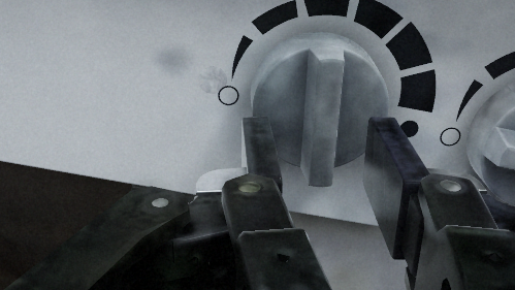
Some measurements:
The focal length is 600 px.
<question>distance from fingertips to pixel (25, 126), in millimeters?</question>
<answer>Approx. 92 mm</answer>
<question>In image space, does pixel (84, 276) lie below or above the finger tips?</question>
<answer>Below</answer>
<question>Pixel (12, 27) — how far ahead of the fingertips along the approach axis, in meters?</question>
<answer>Approx. 0.021 m</answer>
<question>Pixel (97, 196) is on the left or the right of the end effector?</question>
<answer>Left</answer>
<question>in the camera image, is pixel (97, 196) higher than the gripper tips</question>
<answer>No</answer>
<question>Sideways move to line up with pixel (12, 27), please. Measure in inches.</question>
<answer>Left: 3.5 in</answer>
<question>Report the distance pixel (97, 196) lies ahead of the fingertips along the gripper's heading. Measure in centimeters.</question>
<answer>Approx. 28.6 cm</answer>
